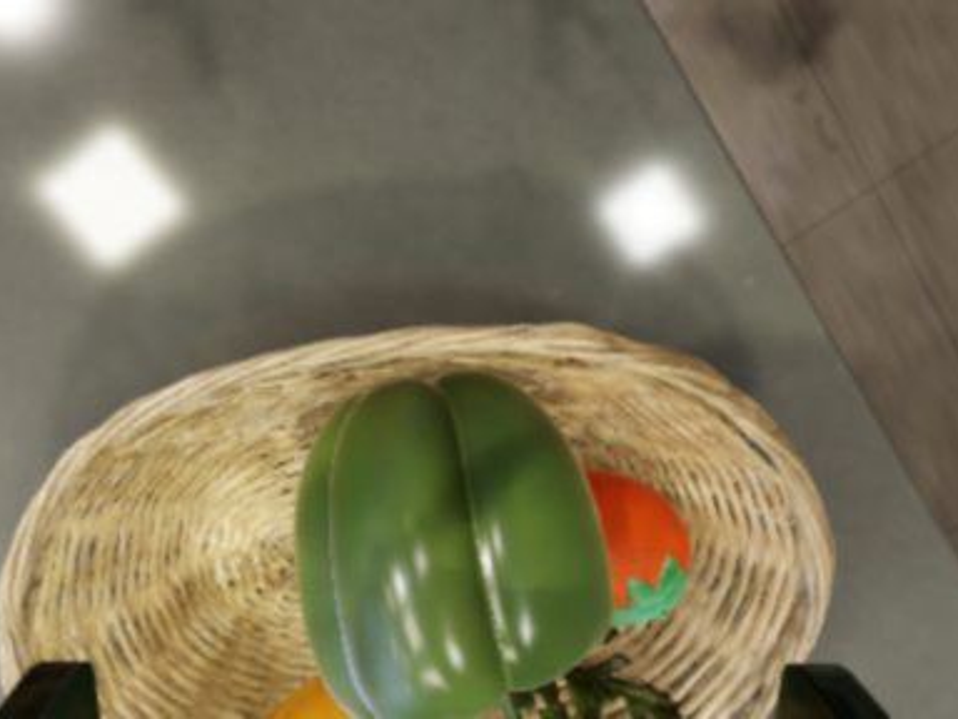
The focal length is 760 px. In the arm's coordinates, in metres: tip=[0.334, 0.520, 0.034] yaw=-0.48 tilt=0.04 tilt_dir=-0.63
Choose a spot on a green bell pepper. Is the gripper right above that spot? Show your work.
Green bell pepper: pixel (475, 515)
Where the gripper would land: (416, 473)
Error right in the picture: about 0.013 m
Error up in the picture: about -0.009 m
Picture right, in the arm's axes = (cos(yaw), sin(yaw)) = (cos(-0.48), sin(-0.48)) = (0.887, -0.462)
Picture up, in the arm's axes = (-sin(yaw), cos(yaw)) = (0.462, 0.887)
Move = error right * picture right + error up * picture up = 0.013 * (0.887, -0.462) + (-0.009) * (0.462, 0.887) = (0.007, -0.014) m
New position = tip + move = (0.334, 0.520) + (0.007, -0.014) = (0.341, 0.506) m
Distance to move = sqrt(0.007^2 + (-0.014)^2) = 0.016 m
Lined up (within 0.02 m)? 0.016 < 0.02, so yes
